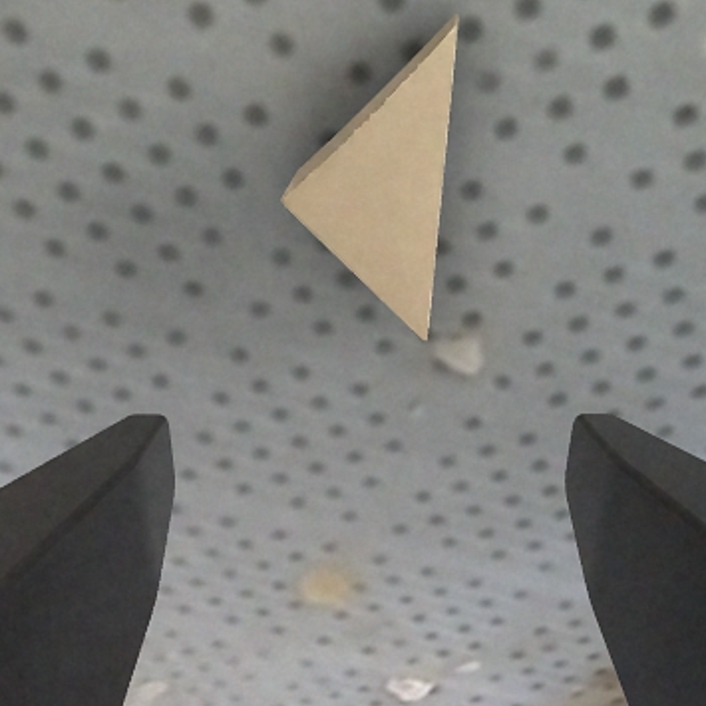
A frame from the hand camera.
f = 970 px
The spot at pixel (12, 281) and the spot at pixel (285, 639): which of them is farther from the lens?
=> spot at pixel (285, 639)
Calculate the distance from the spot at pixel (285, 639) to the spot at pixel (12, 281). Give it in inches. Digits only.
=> 5.4
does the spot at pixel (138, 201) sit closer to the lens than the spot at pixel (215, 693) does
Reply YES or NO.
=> YES
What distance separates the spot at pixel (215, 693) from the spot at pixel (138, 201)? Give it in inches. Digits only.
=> 6.9
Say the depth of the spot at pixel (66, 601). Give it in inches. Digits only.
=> 2.9
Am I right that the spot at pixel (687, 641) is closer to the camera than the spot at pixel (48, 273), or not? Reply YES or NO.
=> YES
